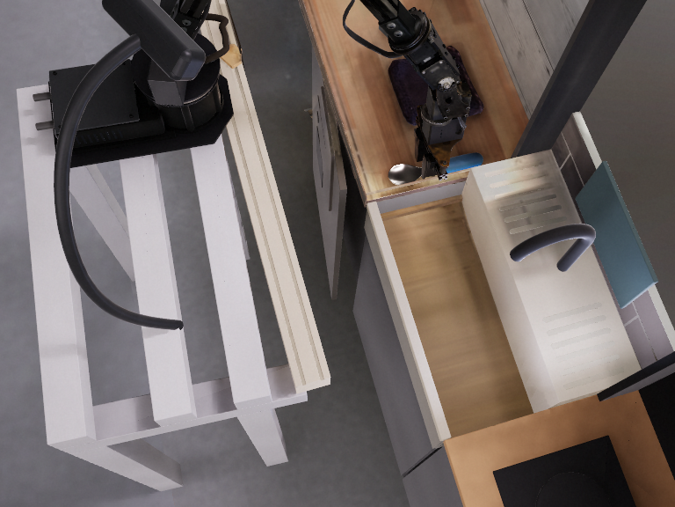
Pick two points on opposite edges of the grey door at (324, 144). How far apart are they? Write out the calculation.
Actual size ≈ 32.2 cm
Opposite edges: (312, 53), (340, 256)
Apparent size = √((340 − 312)² + (256 − 53)²) = 205 px
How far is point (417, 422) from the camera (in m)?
1.09
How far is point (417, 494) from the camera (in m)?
1.24
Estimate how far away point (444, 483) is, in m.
1.00
